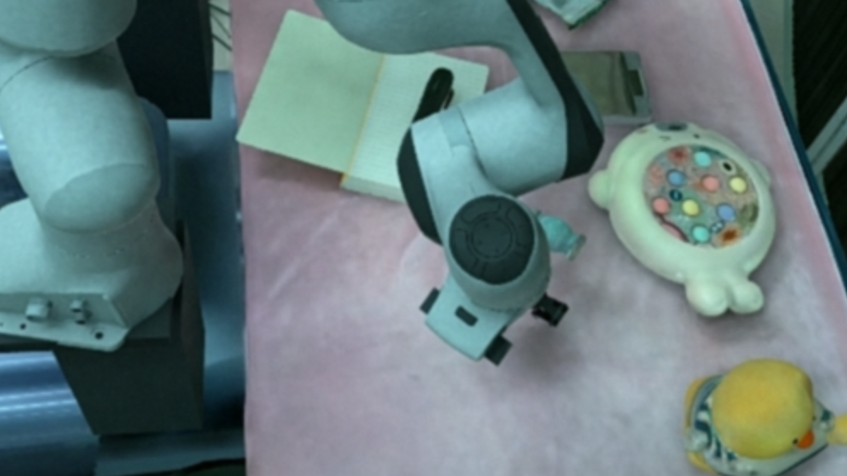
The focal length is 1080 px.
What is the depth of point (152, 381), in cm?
129.2
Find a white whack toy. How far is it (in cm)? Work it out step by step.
Position in the image: (678, 217)
Edge pixels: (620, 142), (759, 264)
Size in the image = sqrt((759 - 620)**2 + (264 - 142)**2) = 185 px
Actual size ~ 22.4 cm
Depth = focal length * actual size / size in the image = 1080 * 22.4 / 185 = 130.8 cm
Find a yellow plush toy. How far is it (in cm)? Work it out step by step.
Position in the image: (726, 423)
Edge pixels: (748, 360), (791, 470)
Size in the image = sqrt((791 - 748)**2 + (470 - 360)**2) = 118 px
Actual size ~ 12.0 cm
Depth = focal length * actual size / size in the image = 1080 * 12.0 / 118 = 109.8 cm
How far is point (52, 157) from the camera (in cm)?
82.9
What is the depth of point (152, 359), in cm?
123.4
